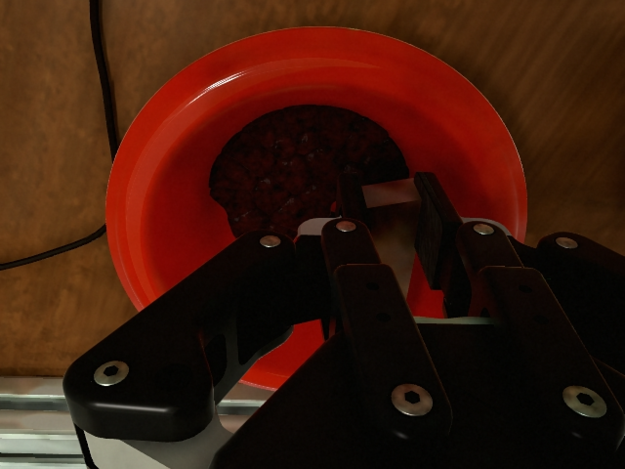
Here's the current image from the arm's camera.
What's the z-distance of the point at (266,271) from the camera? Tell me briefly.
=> Roughly 11.0 cm from the viewpoint.
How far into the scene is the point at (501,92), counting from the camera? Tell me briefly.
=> Approximately 19.9 cm.
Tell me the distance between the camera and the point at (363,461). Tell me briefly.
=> 7.0 cm from the camera.
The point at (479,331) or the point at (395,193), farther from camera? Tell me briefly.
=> Farther: the point at (395,193)
